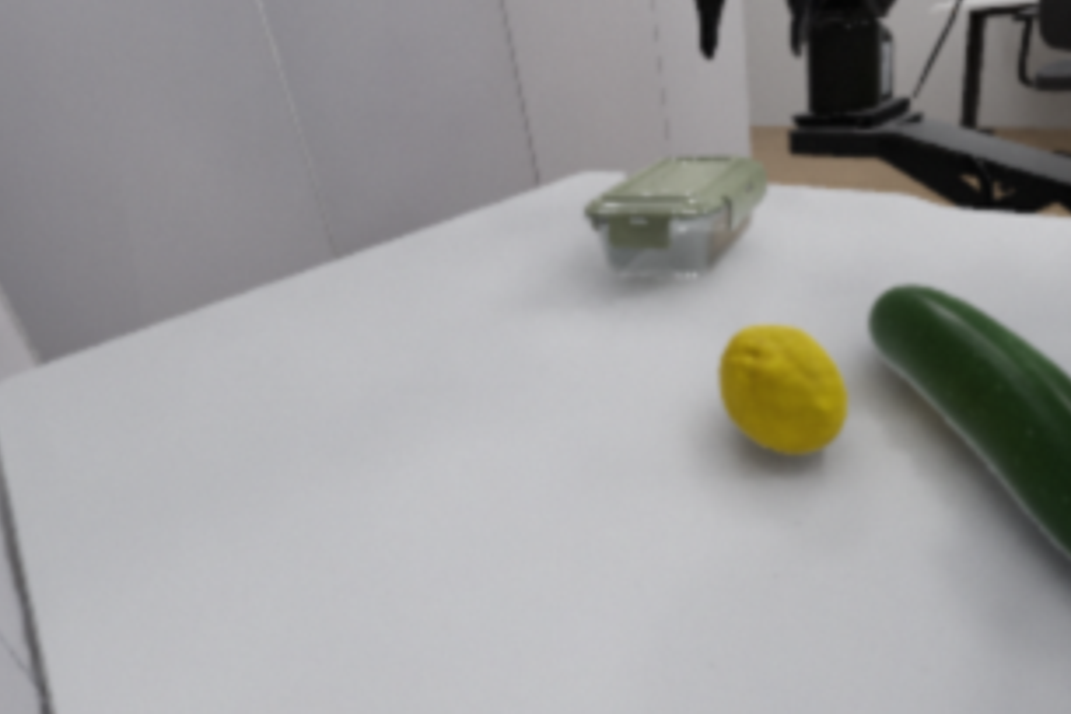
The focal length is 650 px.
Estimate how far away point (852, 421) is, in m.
0.28
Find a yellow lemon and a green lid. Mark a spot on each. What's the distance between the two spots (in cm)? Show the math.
Yellow lemon: pixel (771, 400), depth ≈ 24.8 cm
Green lid: pixel (680, 194), depth ≈ 42.8 cm
Gap in the image plane ≈ 11.2 cm
Depth gap = 42.8 - 24.8 = 18.0 cm
Total distance = sqrt(gap in the image plane^2 + depth gap^2) = sqrt(11.2^2 + 18.0^2) = 21.2 cm
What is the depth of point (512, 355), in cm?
38.7
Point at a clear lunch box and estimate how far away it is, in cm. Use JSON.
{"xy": [705, 236], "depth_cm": 42.9}
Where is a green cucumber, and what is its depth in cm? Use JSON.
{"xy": [953, 348], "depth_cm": 25.4}
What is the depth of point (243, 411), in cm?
37.1
